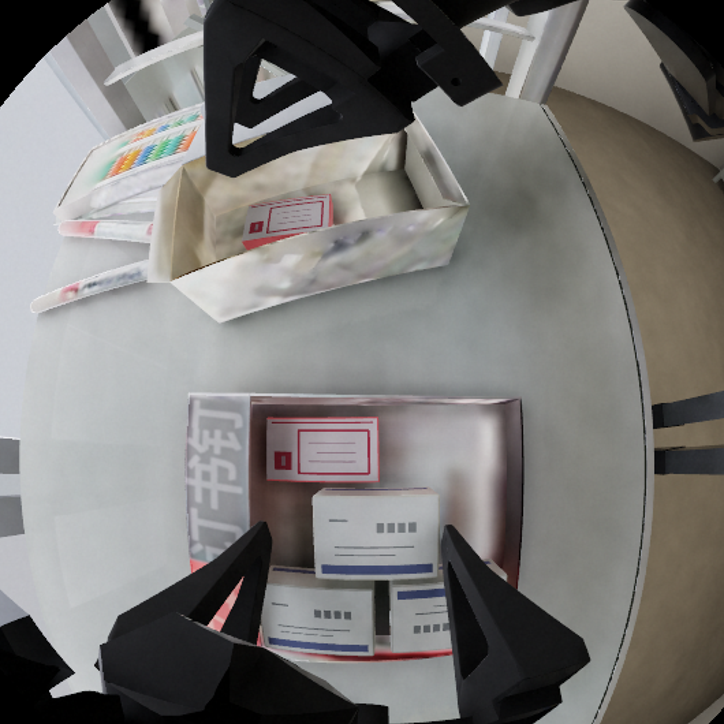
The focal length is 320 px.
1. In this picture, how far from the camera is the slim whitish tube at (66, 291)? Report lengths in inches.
roughly 7.2 inches
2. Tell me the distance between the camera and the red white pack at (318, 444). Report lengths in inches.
roughly 5.7 inches
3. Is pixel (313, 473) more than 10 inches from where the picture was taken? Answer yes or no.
no
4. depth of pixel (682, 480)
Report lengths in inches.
roughly 35.2 inches
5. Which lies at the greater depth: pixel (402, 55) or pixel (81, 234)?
pixel (81, 234)
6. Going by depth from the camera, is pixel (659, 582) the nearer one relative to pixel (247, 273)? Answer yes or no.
no
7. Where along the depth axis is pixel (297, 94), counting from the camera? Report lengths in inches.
roughly 4.4 inches
